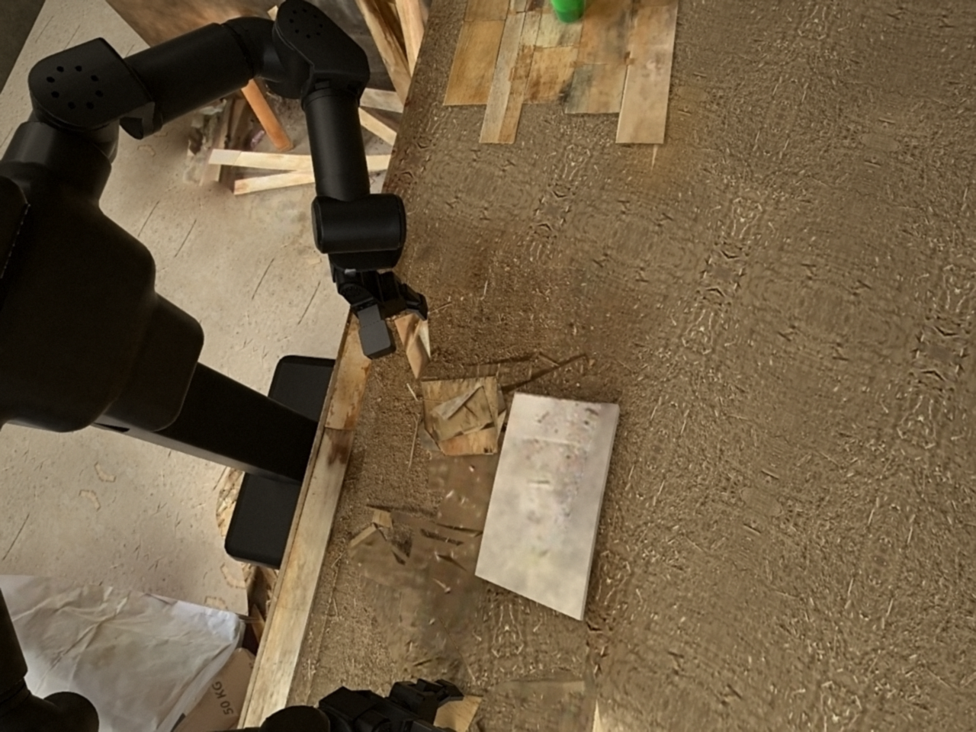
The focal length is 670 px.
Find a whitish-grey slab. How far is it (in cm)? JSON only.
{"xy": [547, 566], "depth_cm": 101.4}
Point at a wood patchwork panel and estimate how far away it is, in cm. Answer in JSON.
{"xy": [601, 65], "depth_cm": 132.4}
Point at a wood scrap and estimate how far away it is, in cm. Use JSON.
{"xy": [420, 355], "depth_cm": 122.8}
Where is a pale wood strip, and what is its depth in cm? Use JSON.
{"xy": [313, 551], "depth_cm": 115.8}
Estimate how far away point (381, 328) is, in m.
1.002
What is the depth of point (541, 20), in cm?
141.1
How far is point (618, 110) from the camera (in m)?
1.277
